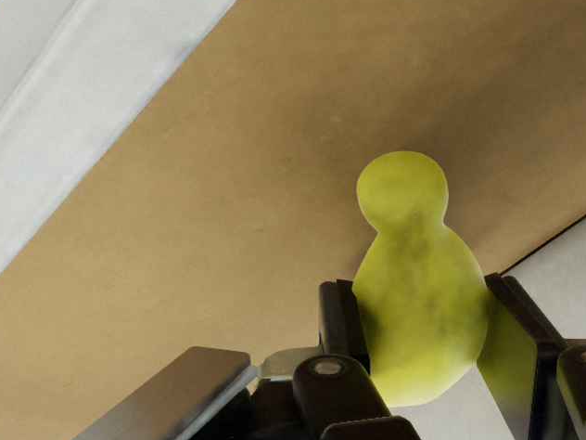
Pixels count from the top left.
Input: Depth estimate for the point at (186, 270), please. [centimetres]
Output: 22.8 cm
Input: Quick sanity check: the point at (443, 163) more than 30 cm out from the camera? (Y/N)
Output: N
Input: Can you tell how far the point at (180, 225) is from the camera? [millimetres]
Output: 212 mm
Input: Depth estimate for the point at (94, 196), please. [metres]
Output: 0.200 m
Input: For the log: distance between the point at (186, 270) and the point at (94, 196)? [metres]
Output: 0.040 m
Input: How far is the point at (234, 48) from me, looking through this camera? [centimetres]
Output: 16.9 cm
